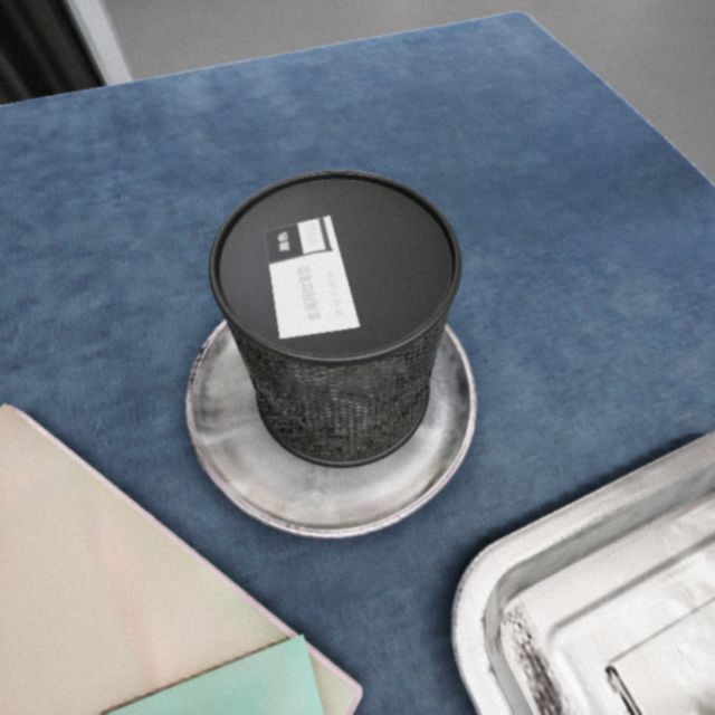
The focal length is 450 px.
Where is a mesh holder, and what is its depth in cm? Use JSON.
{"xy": [377, 251], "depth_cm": 15.0}
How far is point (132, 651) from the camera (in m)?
0.165
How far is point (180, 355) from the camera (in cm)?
24.2
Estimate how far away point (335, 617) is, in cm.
18.1
